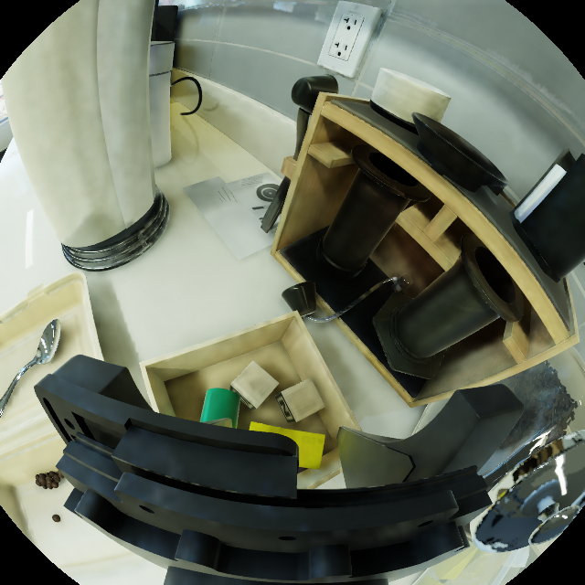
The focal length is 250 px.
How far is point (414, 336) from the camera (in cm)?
21.7
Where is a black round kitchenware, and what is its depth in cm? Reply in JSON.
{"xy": [471, 171], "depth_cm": 10.3}
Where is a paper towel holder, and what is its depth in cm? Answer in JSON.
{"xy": [139, 228], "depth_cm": 24.8}
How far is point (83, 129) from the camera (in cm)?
11.3
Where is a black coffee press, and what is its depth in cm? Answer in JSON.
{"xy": [466, 292], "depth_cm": 15.8}
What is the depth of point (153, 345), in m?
0.215
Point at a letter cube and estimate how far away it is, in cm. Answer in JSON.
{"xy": [250, 385], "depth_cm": 18.9}
